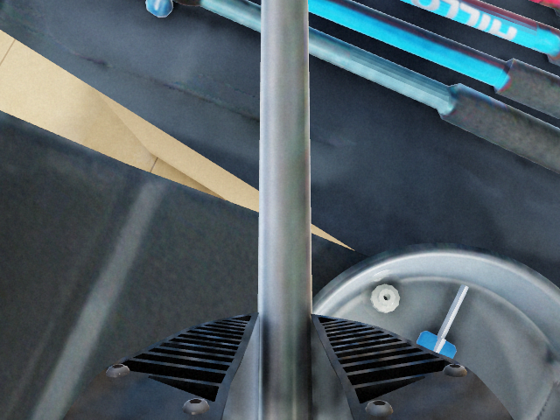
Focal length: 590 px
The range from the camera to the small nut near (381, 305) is 30.4 centimetres.
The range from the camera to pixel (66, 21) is 46.6 centimetres.
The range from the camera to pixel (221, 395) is 9.0 centimetres.
